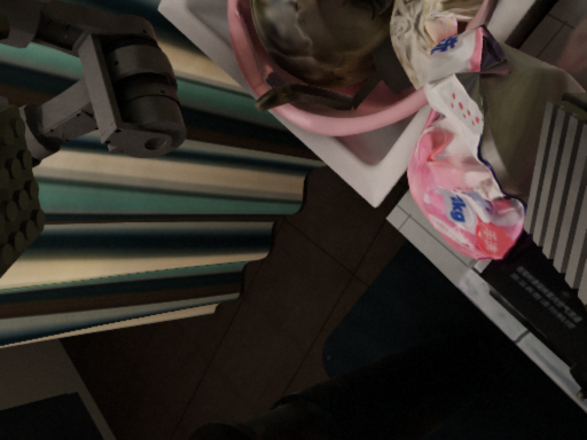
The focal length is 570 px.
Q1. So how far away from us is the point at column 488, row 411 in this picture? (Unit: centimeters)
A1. 119.4cm

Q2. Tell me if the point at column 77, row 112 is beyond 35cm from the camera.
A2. yes

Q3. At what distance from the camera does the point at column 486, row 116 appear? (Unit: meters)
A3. 0.461m

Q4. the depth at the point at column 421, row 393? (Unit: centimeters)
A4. 93.0cm

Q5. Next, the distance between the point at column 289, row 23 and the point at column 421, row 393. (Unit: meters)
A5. 0.609m

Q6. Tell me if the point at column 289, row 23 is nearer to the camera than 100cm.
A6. yes

